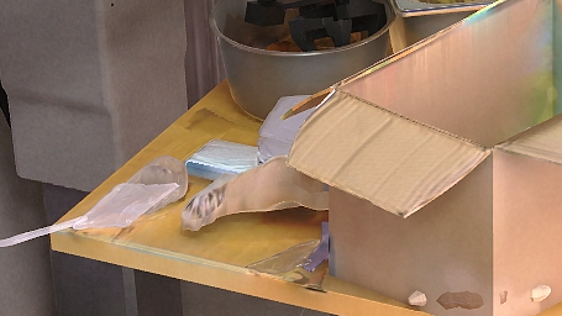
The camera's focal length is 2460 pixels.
distance from camera to the plastic bag at (162, 170) (metres) = 2.48
proximity winner the spot at pixel (42, 277) vs the spot at pixel (251, 74) = spot at pixel (251, 74)
the cardboard box at (419, 125) camera range (metres) = 2.18
the spot at pixel (495, 307) distance from viewpoint (metres) = 2.22
viewer distance to the spot at pixel (486, 66) (metres) = 2.40
distance camera to the spot at pixel (260, 122) (metres) = 2.63
the spot at pixel (109, 259) depth (metres) = 2.43
